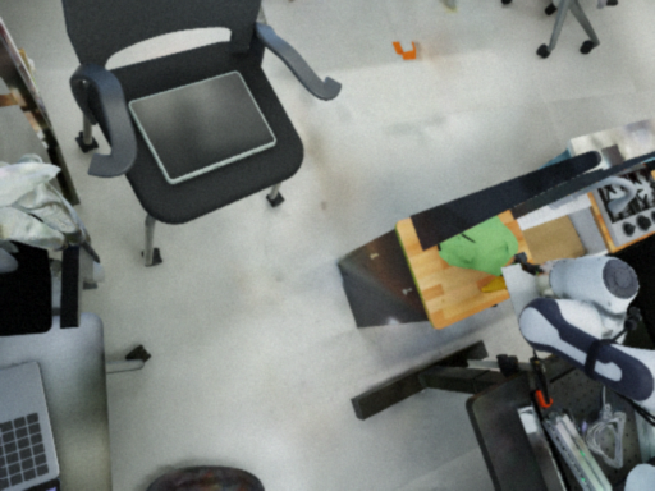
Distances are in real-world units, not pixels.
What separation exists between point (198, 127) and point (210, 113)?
51 mm

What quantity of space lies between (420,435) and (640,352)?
1131mm

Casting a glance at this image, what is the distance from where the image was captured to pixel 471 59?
2129 millimetres

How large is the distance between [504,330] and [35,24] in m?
2.13

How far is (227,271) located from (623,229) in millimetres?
1320

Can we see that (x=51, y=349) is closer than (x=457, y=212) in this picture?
Yes

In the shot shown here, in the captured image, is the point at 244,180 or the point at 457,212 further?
the point at 244,180

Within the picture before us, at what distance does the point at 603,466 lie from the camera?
0.95 meters

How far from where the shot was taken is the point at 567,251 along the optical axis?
1.38 metres

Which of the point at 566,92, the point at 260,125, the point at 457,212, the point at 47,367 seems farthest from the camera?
the point at 566,92

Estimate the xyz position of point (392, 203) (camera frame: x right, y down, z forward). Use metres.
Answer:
(0.272, -0.175, 1.777)

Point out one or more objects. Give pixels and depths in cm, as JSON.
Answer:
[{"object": "grey faucet", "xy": [614, 206], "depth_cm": 117.8}, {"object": "work chair", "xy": [545, 50], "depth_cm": 226.0}, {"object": "angle bar", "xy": [530, 413], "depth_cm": 91.1}, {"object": "dark grey rectangular panel", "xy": [181, 122], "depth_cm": 103.5}]

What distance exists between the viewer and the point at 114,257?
1370 mm

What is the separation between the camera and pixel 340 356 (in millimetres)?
1554

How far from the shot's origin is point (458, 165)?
6.387ft

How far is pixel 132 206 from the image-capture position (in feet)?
4.67

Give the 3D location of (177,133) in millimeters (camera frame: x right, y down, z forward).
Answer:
(-365, -272, 1025)

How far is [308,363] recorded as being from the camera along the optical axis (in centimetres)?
150.8
